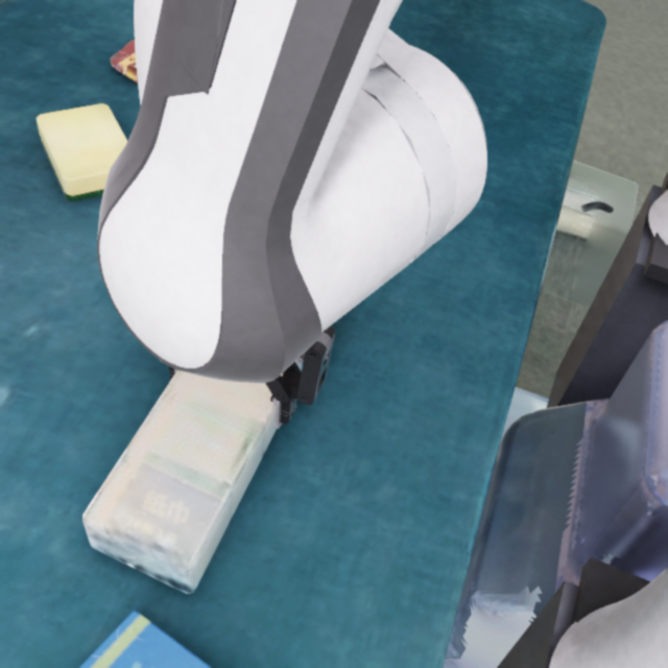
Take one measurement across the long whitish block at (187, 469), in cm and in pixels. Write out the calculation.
Physical size: about 8.3 cm
Endpoints: (131, 441), (242, 497)
Apparent size = sqrt((242 - 131)^2 + (497 - 441)^2) = 124 px
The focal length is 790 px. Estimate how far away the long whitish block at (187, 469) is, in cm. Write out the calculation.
Depth = focal length * physical size / apparent size = 790 * 8.3 / 124 = 52.9 cm
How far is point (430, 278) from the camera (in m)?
0.727
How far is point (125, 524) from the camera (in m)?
0.482
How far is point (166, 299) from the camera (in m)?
0.273
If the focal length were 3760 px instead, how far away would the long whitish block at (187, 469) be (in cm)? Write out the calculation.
Depth = focal length * physical size / apparent size = 3760 * 8.3 / 124 = 251.7 cm
